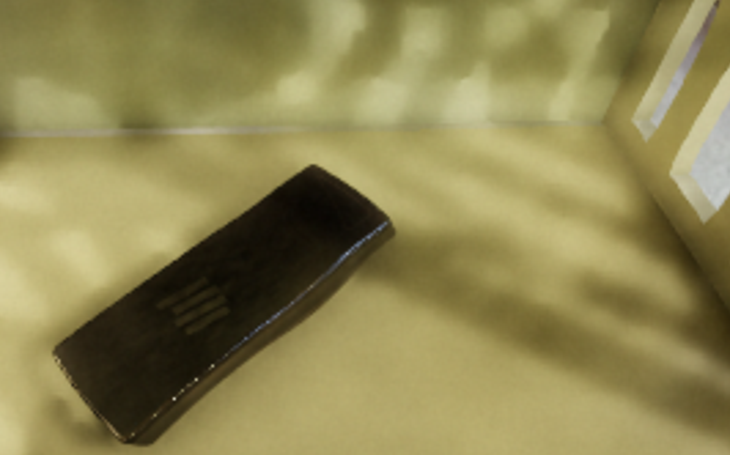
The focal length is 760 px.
does the dark rectangular block at column 209, row 335 sit further than 20 centimeters away from the lens
=> Yes.
Compute the norm of the vector from point column 487, row 368 to the dark rectangular block at column 209, row 335. (in centimeters) Use a full sentence.
=> The distance from point column 487, row 368 to the dark rectangular block at column 209, row 335 is 11.9 centimeters.
Seen from the camera, which is farther off, point column 6, row 371 or point column 20, row 220? Use a full sentence.
=> Between point column 20, row 220 and point column 6, row 371, the one that lies farther from the camera is point column 20, row 220.
What's the camera depth reading for point column 487, row 368? (in centimeters) Use a full sentence.
=> Point column 487, row 368 sits 33.9 centimeters from the camera.
